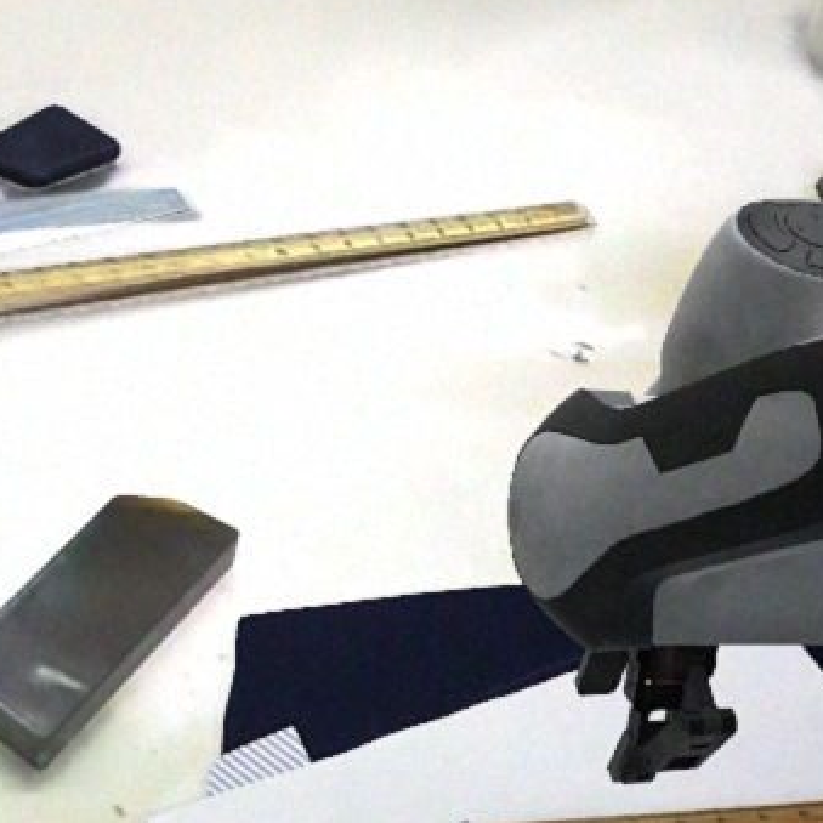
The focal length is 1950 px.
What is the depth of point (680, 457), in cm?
66.8
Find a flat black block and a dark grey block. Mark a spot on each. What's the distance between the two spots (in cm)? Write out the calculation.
Flat black block: pixel (54, 151), depth ≈ 148.6 cm
Dark grey block: pixel (44, 697), depth ≈ 108.9 cm
Offset across the image ≈ 30.0 cm
Depth offset = 148.6 − 108.9 = 39.7 cm
Total distance = √(offset across the image² + depth offset²) = √(30.0² + 39.7²) = 49.8 cm
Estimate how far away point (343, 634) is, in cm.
118.2
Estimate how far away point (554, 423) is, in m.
0.762
